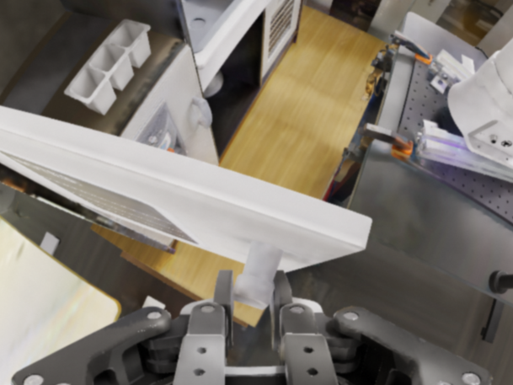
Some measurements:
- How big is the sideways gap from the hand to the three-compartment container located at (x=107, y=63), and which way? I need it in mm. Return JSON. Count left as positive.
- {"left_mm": 197}
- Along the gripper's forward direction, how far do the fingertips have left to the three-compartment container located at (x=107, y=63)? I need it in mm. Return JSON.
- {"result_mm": 280}
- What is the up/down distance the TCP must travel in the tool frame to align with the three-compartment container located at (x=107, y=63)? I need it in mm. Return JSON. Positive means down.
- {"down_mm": -189}
